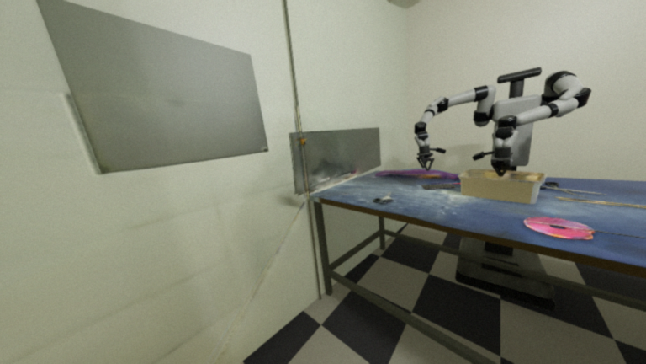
Pick the nearer of the pink spiral lollipop at (574, 229) and the rectangular tray at (523, 190).
Answer: The pink spiral lollipop
How far into the scene is the spot at (514, 83), counting from the camera?
Answer: 1.110 m
Is the spot at (507, 156) more remote from the camera than the spot at (548, 93)? True or false?
Answer: False
What's the distance to the spot at (418, 171) from the camera position?
Answer: 1.359 m
Is the spot at (526, 132) nearer the camera than the spot at (514, 173), or is it the reverse?
Answer: The spot at (514, 173)
From this vantage point, how far off is the spot at (508, 287)?
Answer: 1.239 m
Say how far the spot at (526, 132) is from the rectangular tray at (523, 190).
Answer: 0.599 m
